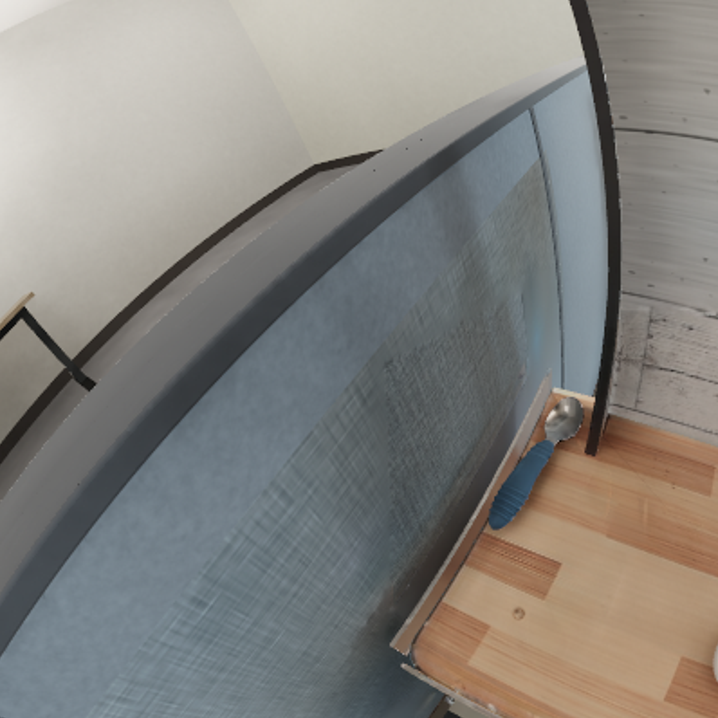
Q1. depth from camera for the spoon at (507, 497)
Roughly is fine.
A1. I'd estimate 27 centimetres.

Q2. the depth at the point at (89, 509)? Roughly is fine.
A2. I'd estimate 11 centimetres.

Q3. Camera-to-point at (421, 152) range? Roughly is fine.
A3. Roughly 24 centimetres.

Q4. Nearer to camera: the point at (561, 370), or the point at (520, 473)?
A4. Going with the point at (520, 473).

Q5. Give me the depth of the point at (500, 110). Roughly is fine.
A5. It's 29 centimetres away.

